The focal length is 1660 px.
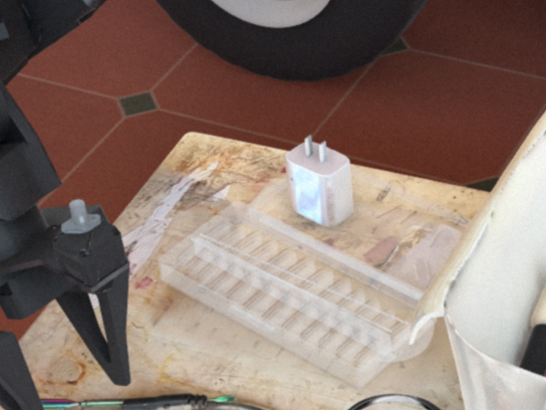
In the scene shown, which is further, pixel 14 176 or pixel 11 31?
pixel 11 31

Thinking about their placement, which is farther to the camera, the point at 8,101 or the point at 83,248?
the point at 8,101

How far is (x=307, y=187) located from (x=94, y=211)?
10.07 inches

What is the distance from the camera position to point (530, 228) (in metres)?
0.960

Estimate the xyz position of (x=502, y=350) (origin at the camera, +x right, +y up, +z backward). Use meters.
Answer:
(0.129, -0.082, -0.931)

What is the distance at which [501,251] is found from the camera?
0.920 metres

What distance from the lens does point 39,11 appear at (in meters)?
0.997

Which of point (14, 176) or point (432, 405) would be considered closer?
point (14, 176)

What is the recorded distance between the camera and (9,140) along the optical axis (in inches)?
34.38

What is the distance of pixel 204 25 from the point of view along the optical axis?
2.471 metres

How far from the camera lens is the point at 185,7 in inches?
97.15

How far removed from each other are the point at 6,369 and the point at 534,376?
0.877ft

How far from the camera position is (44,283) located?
2.820ft

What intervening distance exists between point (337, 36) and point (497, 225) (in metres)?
1.466

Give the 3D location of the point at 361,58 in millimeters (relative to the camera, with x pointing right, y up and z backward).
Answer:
(127, 209, -2369)

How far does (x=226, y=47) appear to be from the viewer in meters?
2.477

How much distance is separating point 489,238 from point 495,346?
0.210ft
